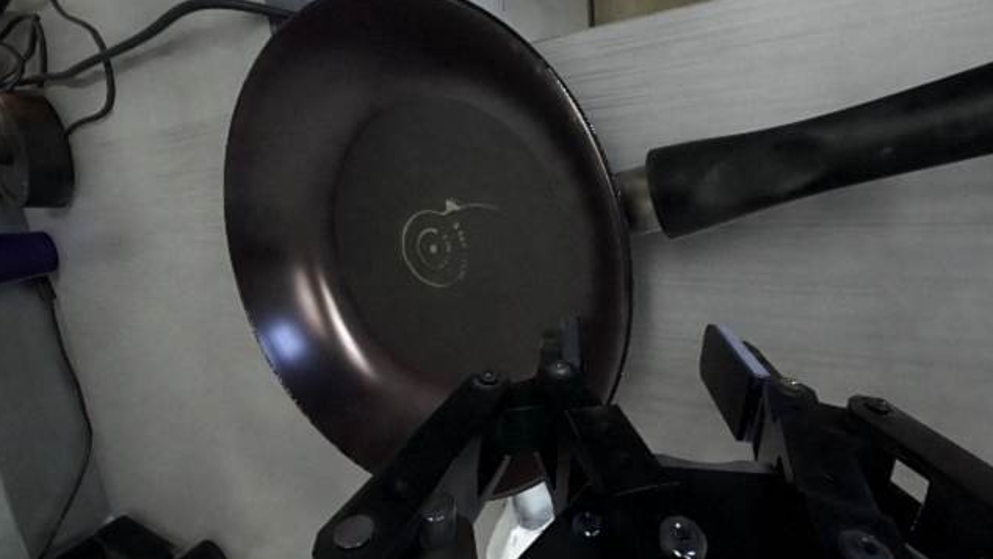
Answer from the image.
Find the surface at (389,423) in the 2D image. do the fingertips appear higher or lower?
higher
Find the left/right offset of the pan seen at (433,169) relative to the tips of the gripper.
11.8 cm to the left
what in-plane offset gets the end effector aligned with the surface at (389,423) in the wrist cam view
16.0 cm to the left / 14.0 cm down
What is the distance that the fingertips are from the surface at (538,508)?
19.6 cm
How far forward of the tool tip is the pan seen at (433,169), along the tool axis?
15.0 cm
